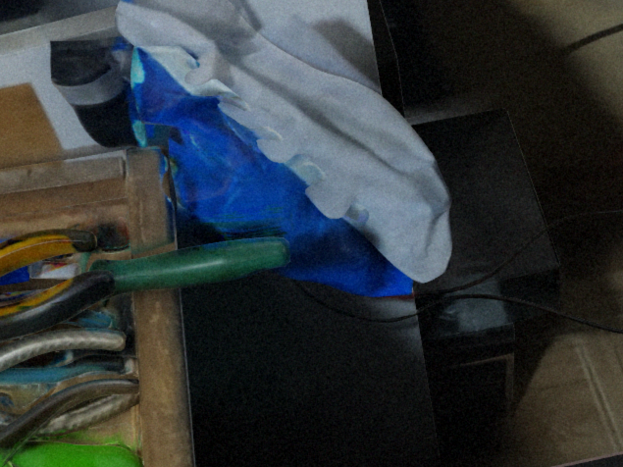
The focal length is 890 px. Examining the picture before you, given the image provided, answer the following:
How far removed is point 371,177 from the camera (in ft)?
1.838

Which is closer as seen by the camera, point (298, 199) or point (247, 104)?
point (247, 104)

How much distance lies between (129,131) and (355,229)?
16.8cm

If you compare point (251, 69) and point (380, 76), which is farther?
point (380, 76)

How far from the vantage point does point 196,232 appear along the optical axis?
58.1cm

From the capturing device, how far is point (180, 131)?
0.508m

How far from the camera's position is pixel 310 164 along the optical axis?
0.532m

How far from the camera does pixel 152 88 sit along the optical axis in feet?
1.569

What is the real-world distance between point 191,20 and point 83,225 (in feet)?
0.457

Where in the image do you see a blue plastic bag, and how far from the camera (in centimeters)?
(221, 179), 51.8 centimeters

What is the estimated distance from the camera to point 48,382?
464mm

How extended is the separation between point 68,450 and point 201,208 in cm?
15.8

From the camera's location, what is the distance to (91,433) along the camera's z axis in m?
0.460

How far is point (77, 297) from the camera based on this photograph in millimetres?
455

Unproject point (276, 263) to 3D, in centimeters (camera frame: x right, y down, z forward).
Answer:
(-1.9, 1.6, 47.2)

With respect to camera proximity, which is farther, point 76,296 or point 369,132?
point 369,132

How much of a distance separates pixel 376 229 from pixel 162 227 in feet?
0.499

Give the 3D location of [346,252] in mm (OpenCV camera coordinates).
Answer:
(23, 12, 592)
